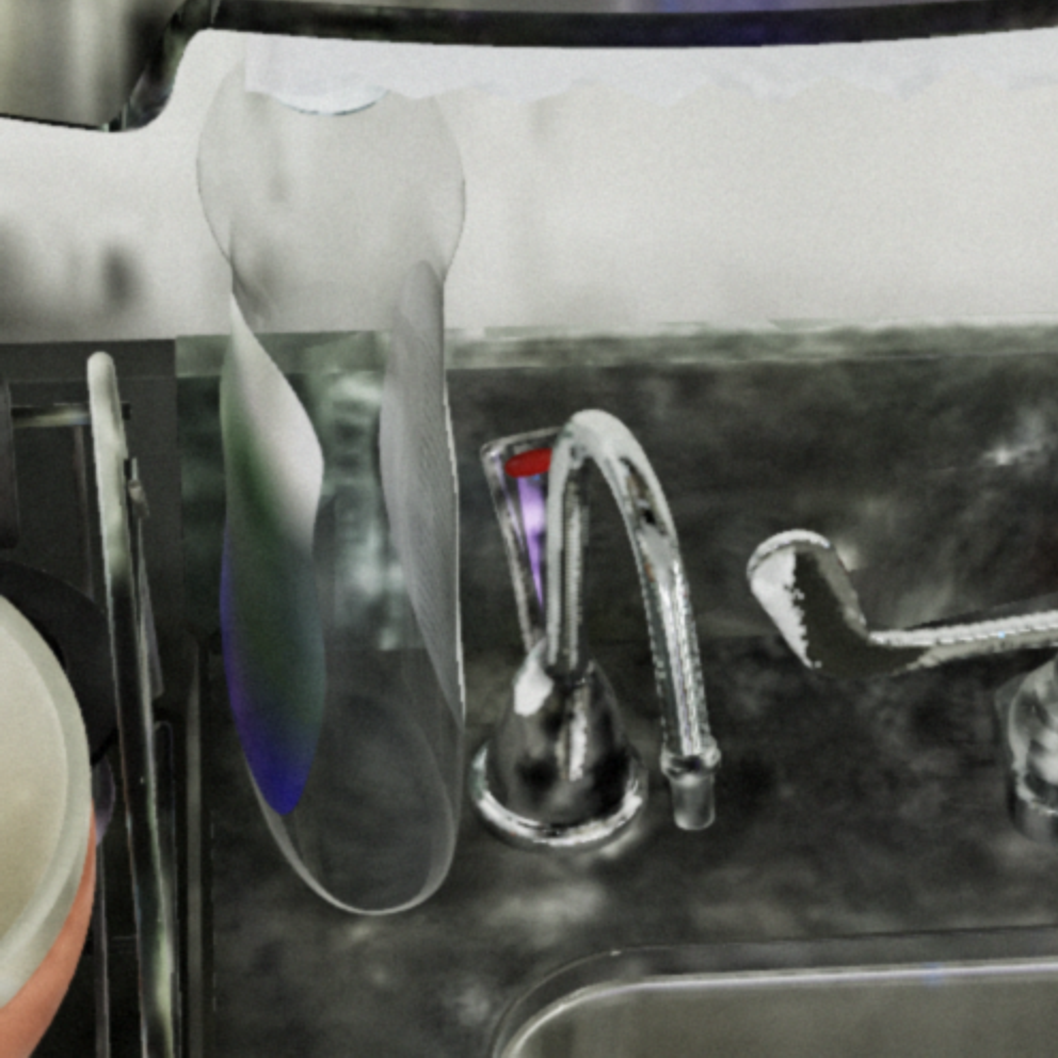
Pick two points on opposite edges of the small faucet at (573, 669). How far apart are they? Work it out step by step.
Actual size ≈ 11.8 cm
Endpoints: (529, 433), (607, 846)
Size in pixels = √((607 − 529)² + (846 − 433)²) = 420 px
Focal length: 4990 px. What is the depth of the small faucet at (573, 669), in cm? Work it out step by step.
Depth = focal length × actual size ÷ size in pixels = 4990 × 11.8 ÷ 420 = 140.2 cm
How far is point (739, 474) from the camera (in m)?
1.37
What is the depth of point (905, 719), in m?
1.39
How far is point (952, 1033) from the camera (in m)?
1.35
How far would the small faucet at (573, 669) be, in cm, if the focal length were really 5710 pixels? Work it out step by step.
Depth = focal length × actual size ÷ size in pixels = 5710 × 11.8 ÷ 420 = 160.4 cm
